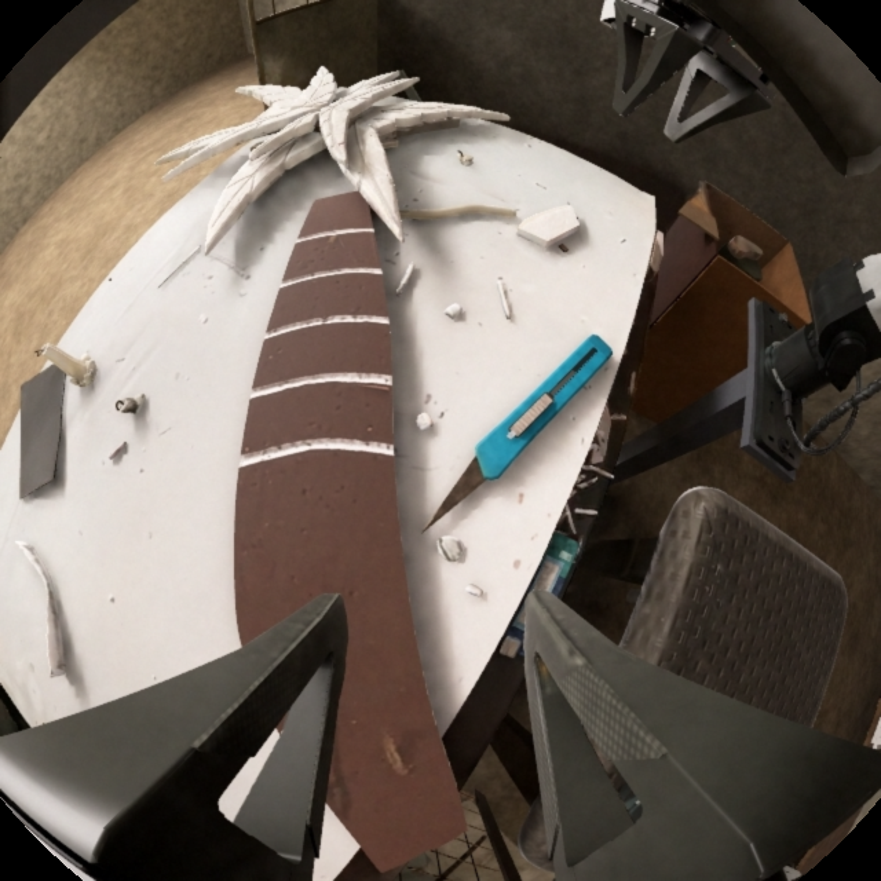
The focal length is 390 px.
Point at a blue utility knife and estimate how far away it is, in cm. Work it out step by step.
Location: (581, 362)
Endpoints: (499, 424), (524, 448)
Apparent size = √((524 − 499)² + (448 − 424)²) = 35 px
Physical size ≈ 2.3 cm
Depth = focal length × physical size ÷ apparent size = 390 × 2.3 ÷ 35 = 25.6 cm
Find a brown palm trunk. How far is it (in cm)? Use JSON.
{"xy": [336, 544], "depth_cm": 21.7}
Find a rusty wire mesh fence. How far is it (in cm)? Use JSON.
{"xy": [496, 840], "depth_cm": 41.9}
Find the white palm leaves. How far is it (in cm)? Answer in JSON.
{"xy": [296, 116], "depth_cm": 30.6}
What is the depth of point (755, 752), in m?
0.021
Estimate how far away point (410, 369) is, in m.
0.270
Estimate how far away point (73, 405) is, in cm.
23.8
